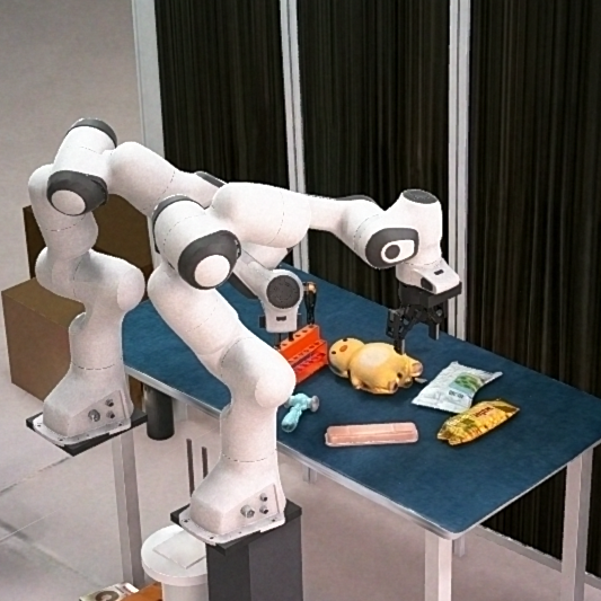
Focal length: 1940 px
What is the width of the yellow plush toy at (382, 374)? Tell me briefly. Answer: 0.4 ft or so.
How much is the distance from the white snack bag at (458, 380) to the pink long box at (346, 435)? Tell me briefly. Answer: About 1.1 ft.
